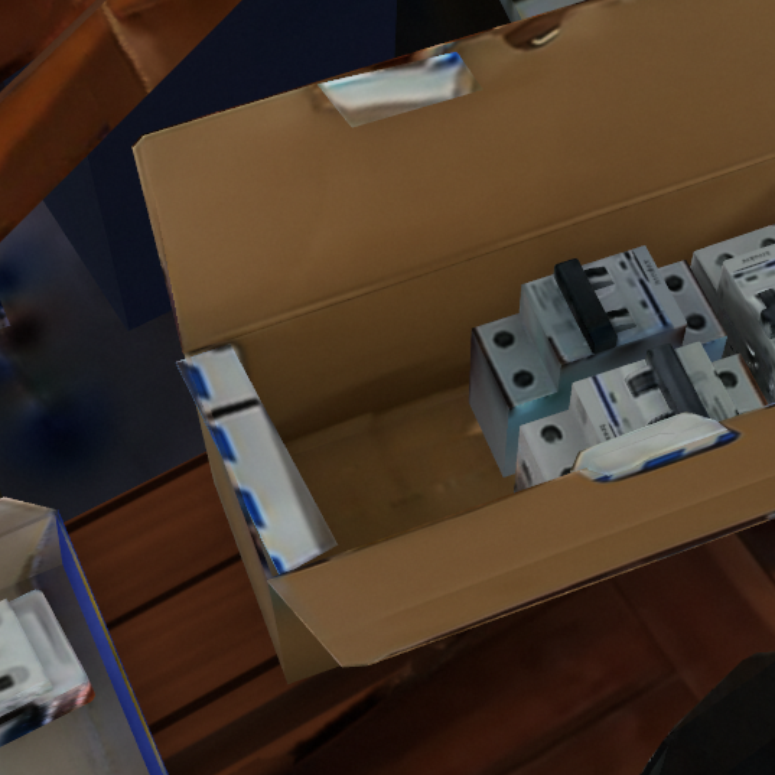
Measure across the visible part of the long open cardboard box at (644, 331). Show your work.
True size: about 18.4 cm
Endpoints: (530, 17), (719, 538)
Size in pixels = sqrt((719 - 530)^2 + (538 - 17)^2) = 554 px
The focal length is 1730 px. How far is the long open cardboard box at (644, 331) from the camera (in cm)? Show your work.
Depth = focal length * true size / size in pixels = 1730 * 18.4 / 554 = 57.5 cm
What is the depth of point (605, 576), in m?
0.506
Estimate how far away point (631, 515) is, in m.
0.546
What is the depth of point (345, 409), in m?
0.694
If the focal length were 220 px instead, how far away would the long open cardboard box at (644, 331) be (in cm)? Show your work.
Depth = focal length * true size / size in pixels = 220 * 18.4 / 554 = 7.3 cm
